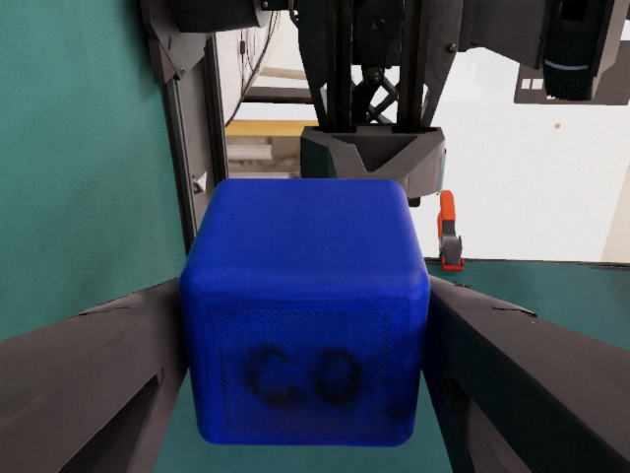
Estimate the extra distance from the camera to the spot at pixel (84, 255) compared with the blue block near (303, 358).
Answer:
319 mm.
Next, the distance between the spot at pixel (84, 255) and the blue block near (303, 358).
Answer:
358 mm.
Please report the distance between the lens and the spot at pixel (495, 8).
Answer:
278 mm.
